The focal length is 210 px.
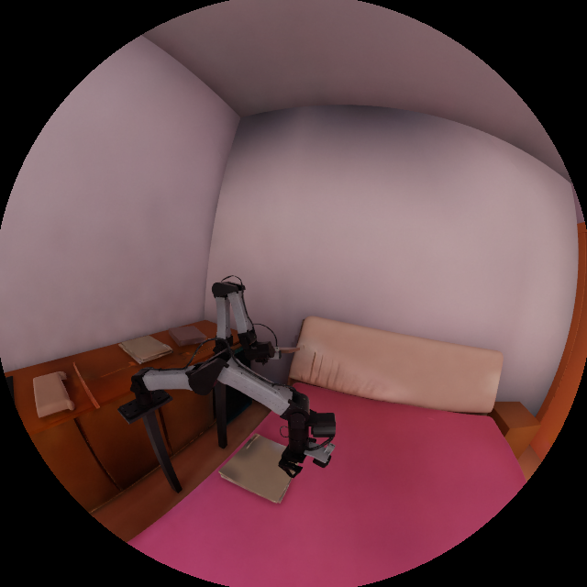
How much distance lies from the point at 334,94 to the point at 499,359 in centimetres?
232.6

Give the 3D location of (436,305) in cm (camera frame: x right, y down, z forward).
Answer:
(93.4, 8.1, 113.2)

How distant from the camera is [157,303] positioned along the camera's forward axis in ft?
4.063

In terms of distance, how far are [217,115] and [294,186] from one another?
100.9 centimetres

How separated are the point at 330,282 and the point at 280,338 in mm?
558

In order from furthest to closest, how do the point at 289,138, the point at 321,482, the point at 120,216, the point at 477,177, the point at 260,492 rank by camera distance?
the point at 289,138 → the point at 477,177 → the point at 120,216 → the point at 321,482 → the point at 260,492

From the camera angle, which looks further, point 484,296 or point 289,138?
point 289,138

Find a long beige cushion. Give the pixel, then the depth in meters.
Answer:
[448,374], 0.994 meters

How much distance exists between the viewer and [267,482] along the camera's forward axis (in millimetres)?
470

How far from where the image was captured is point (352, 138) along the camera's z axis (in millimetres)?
1196

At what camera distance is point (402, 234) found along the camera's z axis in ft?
3.847

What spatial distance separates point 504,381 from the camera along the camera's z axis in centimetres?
92.1

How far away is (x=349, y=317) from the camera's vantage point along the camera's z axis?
133.5 cm

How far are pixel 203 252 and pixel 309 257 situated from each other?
89.7cm

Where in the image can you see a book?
(261,456)

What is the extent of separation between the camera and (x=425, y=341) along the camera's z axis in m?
1.106

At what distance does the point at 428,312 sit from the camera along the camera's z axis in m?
1.153

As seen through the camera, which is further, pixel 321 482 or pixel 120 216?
pixel 120 216

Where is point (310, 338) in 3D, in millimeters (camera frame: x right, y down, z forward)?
(109, 292, 1308)
